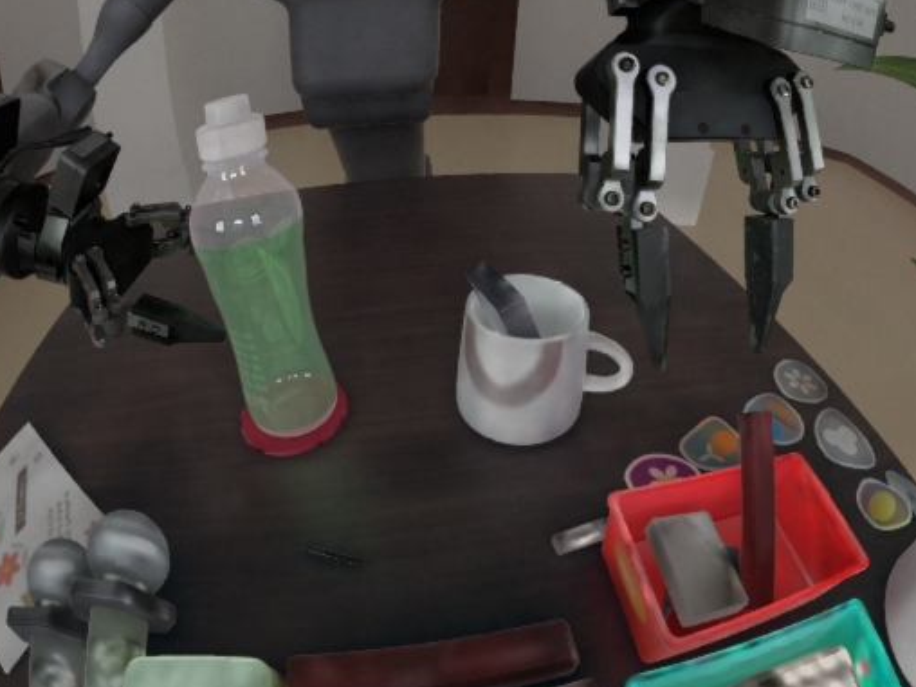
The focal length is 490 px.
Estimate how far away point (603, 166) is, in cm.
14.9
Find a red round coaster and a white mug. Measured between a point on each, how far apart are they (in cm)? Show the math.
Red round coaster: pixel (291, 444), depth ≈ 32.4 cm
White mug: pixel (527, 392), depth ≈ 31.6 cm
Gap across the image ≈ 17.6 cm
Depth gap = 32.4 - 31.6 = 0.8 cm
Straight-line distance = sqrt(gap across the image^2 + depth gap^2) = sqrt(17.6^2 + 0.8^2) = 17.6 cm
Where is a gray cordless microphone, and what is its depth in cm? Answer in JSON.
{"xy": [130, 604], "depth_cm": 17.2}
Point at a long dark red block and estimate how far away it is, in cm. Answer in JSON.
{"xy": [444, 675], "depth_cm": 20.2}
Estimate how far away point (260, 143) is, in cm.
21.4
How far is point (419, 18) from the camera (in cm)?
50.0
